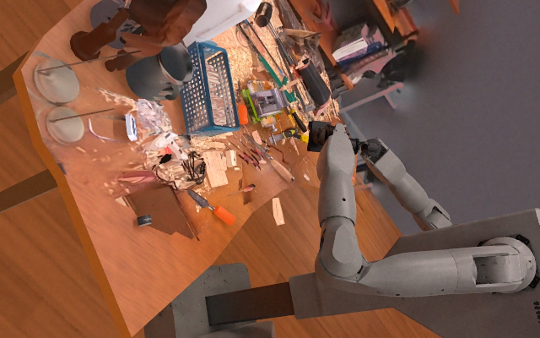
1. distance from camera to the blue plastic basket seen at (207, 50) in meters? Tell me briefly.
Around 1.69 m.
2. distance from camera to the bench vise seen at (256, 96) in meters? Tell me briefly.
Around 1.84 m.
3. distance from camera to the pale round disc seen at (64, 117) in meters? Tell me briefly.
Around 1.26 m.
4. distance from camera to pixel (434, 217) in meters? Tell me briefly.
Around 2.08 m.
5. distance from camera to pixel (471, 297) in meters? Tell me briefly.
Around 1.56 m.
